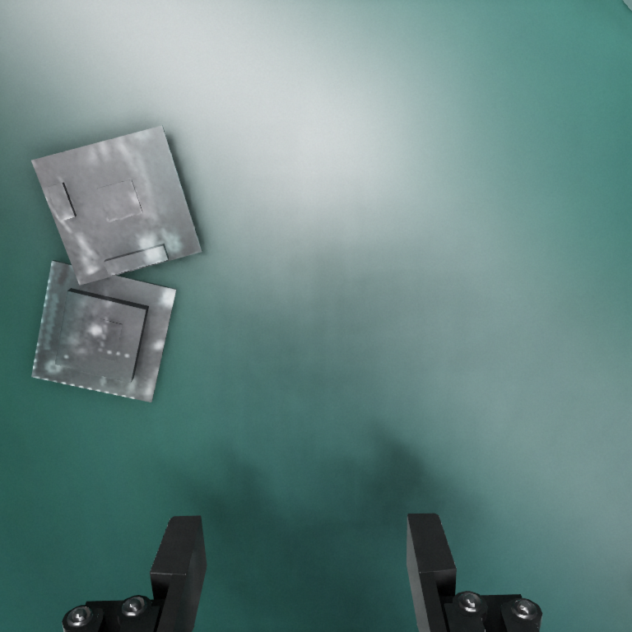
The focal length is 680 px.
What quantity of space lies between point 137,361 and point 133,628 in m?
0.099

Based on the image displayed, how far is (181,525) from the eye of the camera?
0.157 m

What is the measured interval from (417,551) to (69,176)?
0.452 feet

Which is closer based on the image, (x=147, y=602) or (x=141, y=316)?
(x=147, y=602)

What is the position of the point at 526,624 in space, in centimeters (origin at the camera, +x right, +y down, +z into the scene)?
(4.0, 5.8, 12.8)

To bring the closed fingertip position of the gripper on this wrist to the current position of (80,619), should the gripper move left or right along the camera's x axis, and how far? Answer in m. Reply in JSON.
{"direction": "left", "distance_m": 0.043}

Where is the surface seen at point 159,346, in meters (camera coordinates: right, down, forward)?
(-0.049, 0.009, 0.214)

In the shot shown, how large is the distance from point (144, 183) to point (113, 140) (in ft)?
0.047

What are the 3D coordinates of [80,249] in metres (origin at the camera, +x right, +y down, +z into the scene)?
(-0.070, -0.020, 0.200)

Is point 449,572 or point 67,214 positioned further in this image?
point 67,214

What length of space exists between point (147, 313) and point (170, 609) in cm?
10.1

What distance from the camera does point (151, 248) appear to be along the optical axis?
200mm

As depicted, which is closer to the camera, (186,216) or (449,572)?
(449,572)

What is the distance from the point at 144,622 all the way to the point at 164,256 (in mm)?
105

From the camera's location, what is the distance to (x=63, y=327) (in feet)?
0.677

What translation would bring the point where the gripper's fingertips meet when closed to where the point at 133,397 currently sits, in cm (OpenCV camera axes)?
(-5.6, -2.9, 5.7)

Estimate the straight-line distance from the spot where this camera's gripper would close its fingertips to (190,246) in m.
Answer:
0.094

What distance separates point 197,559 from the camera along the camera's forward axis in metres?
0.153

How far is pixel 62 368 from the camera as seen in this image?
214mm

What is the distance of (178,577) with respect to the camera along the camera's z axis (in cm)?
14.1

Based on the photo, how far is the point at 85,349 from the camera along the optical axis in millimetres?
208

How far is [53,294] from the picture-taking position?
8.19 inches

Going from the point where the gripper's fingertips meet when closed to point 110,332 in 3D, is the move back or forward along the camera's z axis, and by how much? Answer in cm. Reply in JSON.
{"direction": "forward", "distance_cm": 4.6}

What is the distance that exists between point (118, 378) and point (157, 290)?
0.030 metres

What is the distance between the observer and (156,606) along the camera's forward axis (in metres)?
0.138
